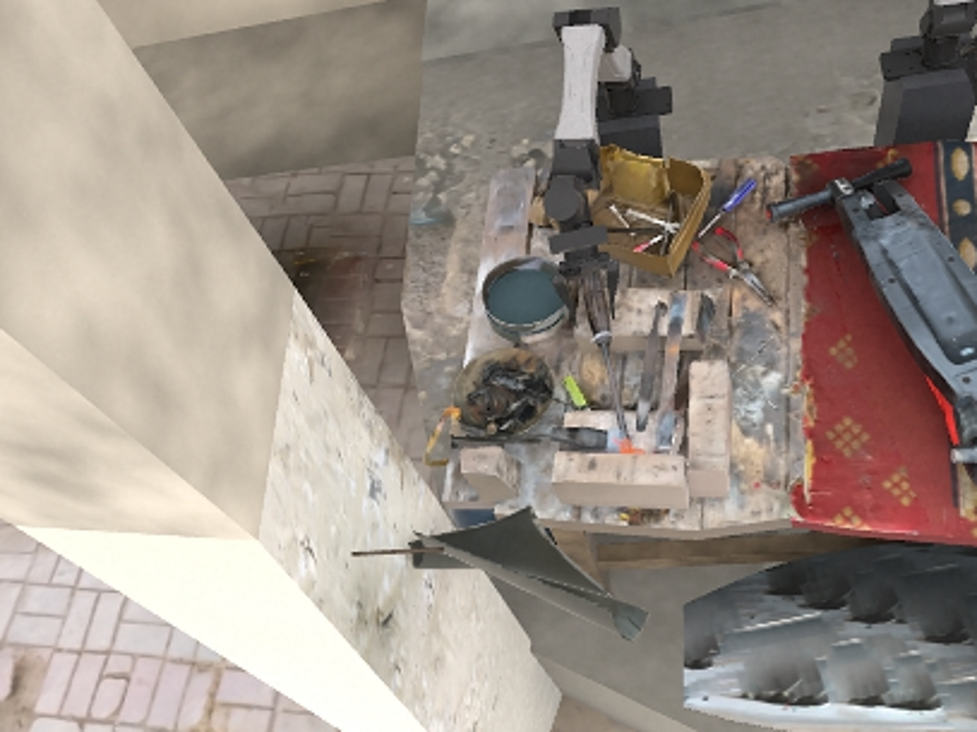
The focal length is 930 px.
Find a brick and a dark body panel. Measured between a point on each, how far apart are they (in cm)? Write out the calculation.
Brick: pixel (706, 399), depth ≈ 144.3 cm
Dark body panel: pixel (505, 558), depth ≈ 137.2 cm
Offset in the image plane ≈ 39.5 cm
Depth offset = 144.3 - 137.2 = 7.1 cm
Total distance = sqrt(offset in the image plane^2 + depth offset^2) = sqrt(39.5^2 + 7.1^2) = 40.1 cm
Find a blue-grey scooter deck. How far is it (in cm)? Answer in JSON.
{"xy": [937, 286], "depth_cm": 145.9}
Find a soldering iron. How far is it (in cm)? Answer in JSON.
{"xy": [589, 284], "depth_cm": 158.3}
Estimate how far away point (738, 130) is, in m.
2.81
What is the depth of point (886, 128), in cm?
192.8
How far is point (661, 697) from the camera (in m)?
2.09
